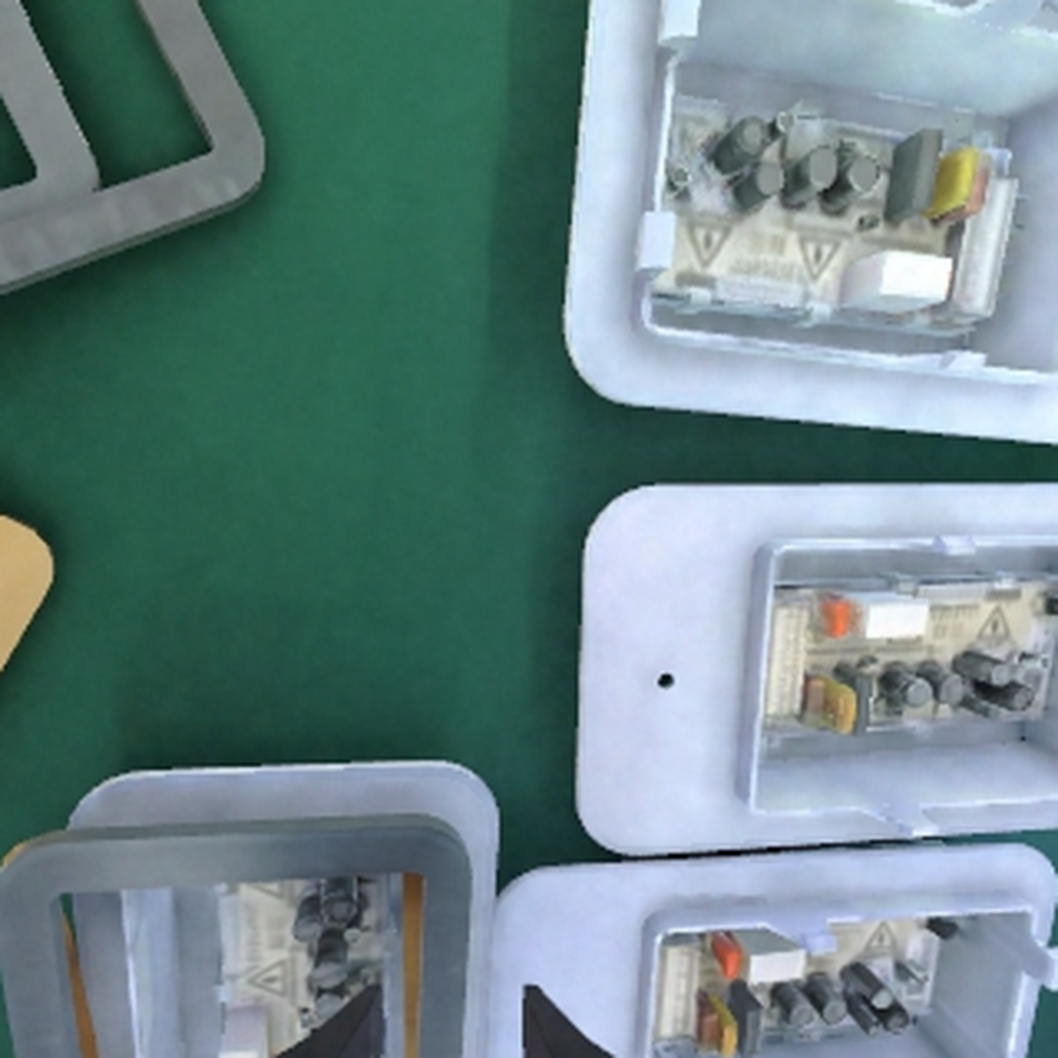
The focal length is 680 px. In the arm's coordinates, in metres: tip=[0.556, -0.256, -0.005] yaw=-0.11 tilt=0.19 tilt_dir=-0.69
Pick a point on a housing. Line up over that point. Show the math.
Housing: pixel (854, 170)
Spot straight below the gripper: (445, 971)
Offset right in the image ≈ 0.106 m
Offset up in the image ≈ 0.185 m
Image right, in the arm's axes = (cos(yaw), sin(yaw)) = (cos(-0.11), sin(-0.11)) = (0.994, -0.110)
Image up, in the arm's axes = (-sin(yaw), cos(yaw)) = (0.110, 0.994)
Move = offset right × image right + offset up × image up = 0.106 × (0.994, -0.110) + 0.185 × (0.110, 0.994) = (0.126, 0.172) m
Goal = tip + move = (0.556, -0.256) + (0.126, 0.172) = (0.682, -0.084) m
Length of the move = √(0.126² + 0.172²) = 0.213 m
Lined up before the move (within 0.02 m)? 0.213 ≥ 0.02, so no
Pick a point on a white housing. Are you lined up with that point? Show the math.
White housing: pixel (904, 729)
Spot straight below the gripper: (445, 971)
Offset right in the image ≈ 0.151 m
Offset up in the image ≈ 0.032 m
Image right, in the arm's axes = (cos(yaw), sin(yaw)) = (cos(-0.11), sin(-0.11)) = (0.994, -0.110)
Image up, in the arm's axes = (-sin(yaw), cos(yaw)) = (0.110, 0.994)
Move = offset right × image right + offset up × image up = 0.151 × (0.994, -0.110) + 0.032 × (0.110, 0.994) = (0.154, 0.015) m
Goal = tip + move = (0.556, -0.256) + (0.154, 0.015) = (0.710, -0.241) m
Length of the move = √(0.154² + 0.015²) = 0.155 m
Lined up (within 0.02 m)? 0.155 ≥ 0.02, so no
